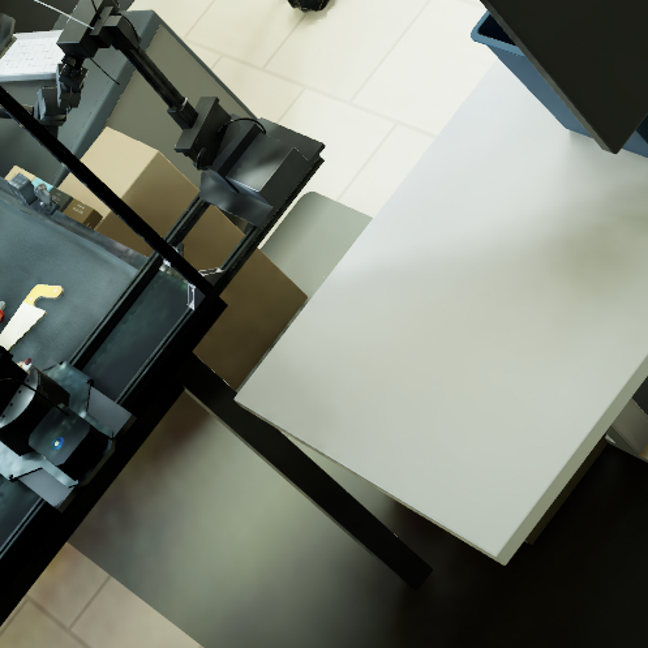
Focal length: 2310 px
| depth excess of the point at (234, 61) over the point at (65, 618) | 0.8 m |
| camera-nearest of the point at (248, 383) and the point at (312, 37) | The point at (248, 383) |
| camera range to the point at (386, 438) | 3.2 m |
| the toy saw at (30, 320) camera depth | 3.8 m |
